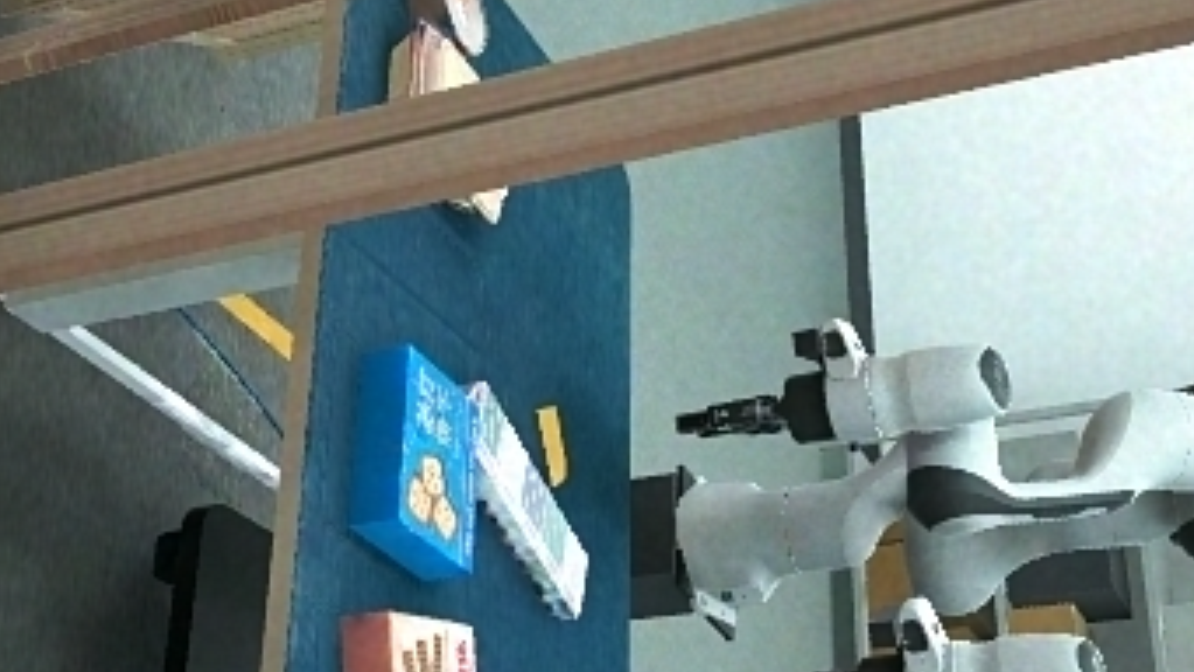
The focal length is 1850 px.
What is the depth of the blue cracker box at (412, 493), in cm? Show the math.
True size ≈ 19.5 cm
Edges: (408, 570), (421, 357)
Apparent size = √((421 - 408)² + (570 - 357)²) = 213 px
Depth = focal length · true size / apparent size = 1850 · 19.5 / 213 = 169.4 cm
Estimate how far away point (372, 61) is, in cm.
181.1
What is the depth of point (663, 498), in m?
2.414
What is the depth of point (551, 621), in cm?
198.0
